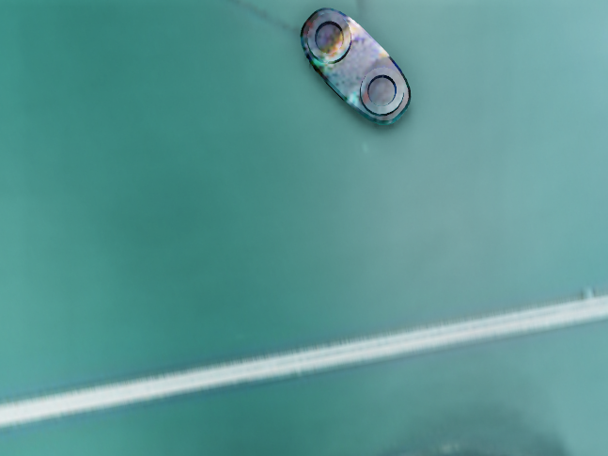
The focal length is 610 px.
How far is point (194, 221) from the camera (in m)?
0.173
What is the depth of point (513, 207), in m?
0.172
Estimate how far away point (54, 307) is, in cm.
17.5
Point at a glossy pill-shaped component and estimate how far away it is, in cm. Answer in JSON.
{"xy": [389, 99], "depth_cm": 16.5}
